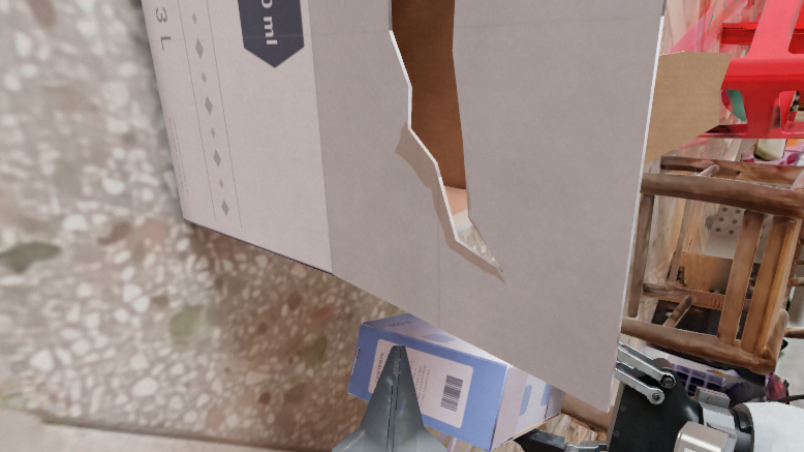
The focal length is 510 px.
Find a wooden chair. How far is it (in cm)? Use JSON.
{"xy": [783, 267], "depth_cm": 91.8}
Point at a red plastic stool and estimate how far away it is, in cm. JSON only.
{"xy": [778, 60], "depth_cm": 100.2}
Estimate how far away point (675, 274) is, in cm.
128.4
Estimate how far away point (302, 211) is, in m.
0.262
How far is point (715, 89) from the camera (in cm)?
33.9
